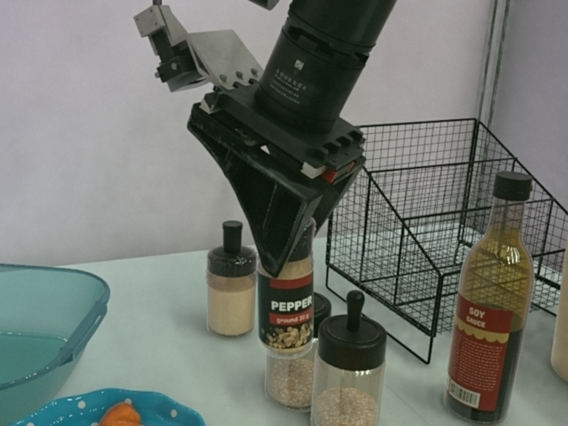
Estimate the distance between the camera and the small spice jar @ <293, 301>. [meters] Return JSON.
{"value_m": 0.428}
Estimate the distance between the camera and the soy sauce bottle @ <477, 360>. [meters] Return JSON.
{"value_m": 0.577}
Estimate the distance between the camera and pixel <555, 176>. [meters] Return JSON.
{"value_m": 1.036}
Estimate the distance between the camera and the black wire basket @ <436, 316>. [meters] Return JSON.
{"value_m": 0.675}
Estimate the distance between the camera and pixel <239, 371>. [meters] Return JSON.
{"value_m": 0.666}
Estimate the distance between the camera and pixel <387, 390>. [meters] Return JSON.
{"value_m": 0.648}
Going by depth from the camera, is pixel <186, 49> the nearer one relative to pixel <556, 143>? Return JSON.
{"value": true}
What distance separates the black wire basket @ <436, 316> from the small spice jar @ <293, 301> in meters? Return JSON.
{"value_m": 0.300}
